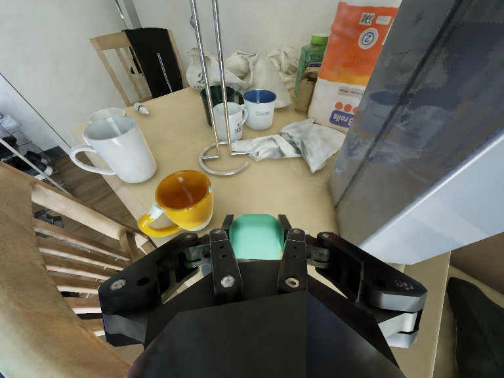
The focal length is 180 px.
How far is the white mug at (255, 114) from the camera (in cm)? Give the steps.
Physical size ≈ 12.6 cm
Opposite edges: (253, 129), (260, 89)
Size in pixels = √((260 - 253)² + (129 - 89)²) = 41 px
Distance = focal length × physical size / size in pixels = 180 × 12.6 / 41 = 55.3 cm
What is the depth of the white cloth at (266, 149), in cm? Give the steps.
Physical size ≈ 5.7 cm
Opposite edges: (265, 136), (267, 157)
Size in pixels = √((267 - 265)² + (157 - 136)²) = 21 px
Distance = focal length × physical size / size in pixels = 180 × 5.7 / 21 = 48.9 cm
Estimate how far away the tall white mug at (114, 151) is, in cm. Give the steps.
Physical size ≈ 12.9 cm
Opposite edges: (108, 174), (125, 115)
Size in pixels = √((125 - 108)² + (174 - 115)²) = 61 px
Distance = focal length × physical size / size in pixels = 180 × 12.9 / 61 = 38.1 cm
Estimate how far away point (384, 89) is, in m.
0.225
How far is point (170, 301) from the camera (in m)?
0.072
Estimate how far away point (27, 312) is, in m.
0.175
